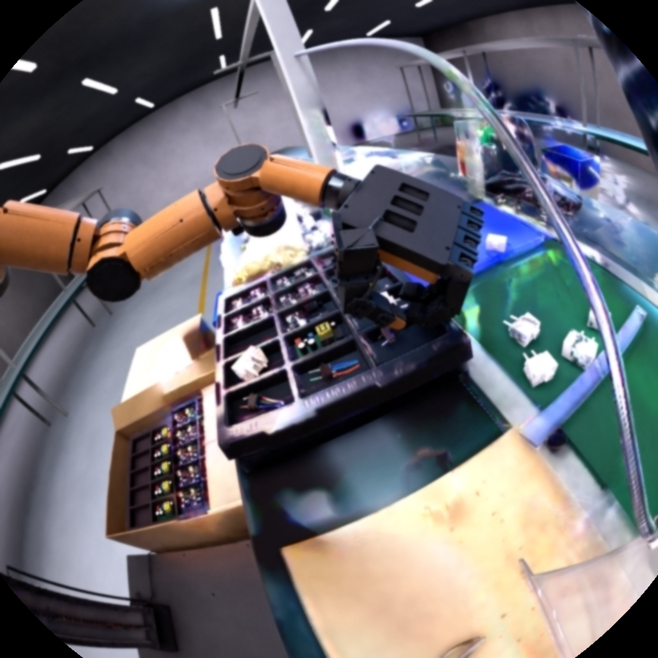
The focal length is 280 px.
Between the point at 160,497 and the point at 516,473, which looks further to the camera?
the point at 160,497

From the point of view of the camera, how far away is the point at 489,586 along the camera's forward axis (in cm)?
17.0

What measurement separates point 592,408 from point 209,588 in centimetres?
95.7

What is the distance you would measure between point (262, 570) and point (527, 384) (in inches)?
17.00

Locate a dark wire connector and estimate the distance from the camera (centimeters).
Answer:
(326,373), 37.4 centimeters

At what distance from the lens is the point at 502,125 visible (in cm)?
15.6

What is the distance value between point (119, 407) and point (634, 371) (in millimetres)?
1406

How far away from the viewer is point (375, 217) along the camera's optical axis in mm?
263

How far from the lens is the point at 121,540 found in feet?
1.681

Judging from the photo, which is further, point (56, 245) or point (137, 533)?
point (137, 533)

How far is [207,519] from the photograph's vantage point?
21.14 inches

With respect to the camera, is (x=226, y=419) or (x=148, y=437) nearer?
(x=226, y=419)

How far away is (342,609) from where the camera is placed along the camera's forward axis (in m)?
0.199

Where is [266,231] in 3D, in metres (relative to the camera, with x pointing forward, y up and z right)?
(0.423, 0.154, -0.099)

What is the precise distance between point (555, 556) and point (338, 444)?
12.44 inches

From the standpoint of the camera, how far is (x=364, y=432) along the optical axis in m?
0.363

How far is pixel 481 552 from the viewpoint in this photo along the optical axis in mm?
203

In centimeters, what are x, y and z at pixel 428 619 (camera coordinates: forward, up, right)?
(16.6, -29.7, 10.2)
